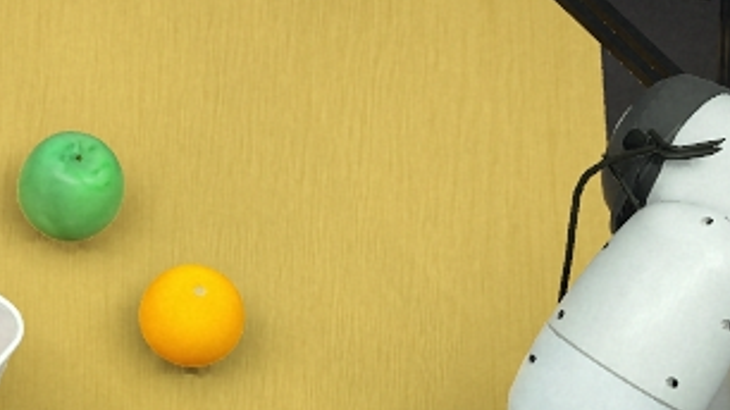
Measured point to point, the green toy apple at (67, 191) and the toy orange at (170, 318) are 0.12 m apart.
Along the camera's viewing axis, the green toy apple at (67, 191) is 3.30 m out.
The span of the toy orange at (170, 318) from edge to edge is 0.08 m.
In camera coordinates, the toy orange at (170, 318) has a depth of 3.27 m.
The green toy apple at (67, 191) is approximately 0.08 m in width.
